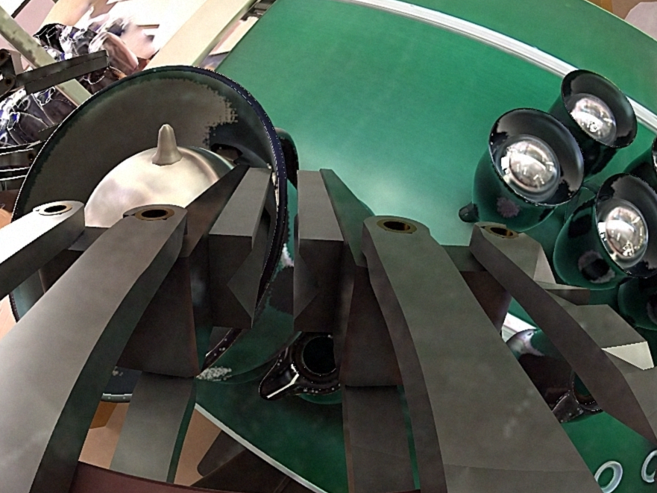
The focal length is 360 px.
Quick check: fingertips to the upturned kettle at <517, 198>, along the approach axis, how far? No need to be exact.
22 cm.
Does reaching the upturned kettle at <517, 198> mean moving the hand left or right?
Right.
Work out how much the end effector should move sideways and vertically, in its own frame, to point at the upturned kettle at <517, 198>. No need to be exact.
25 cm right, then 6 cm down.
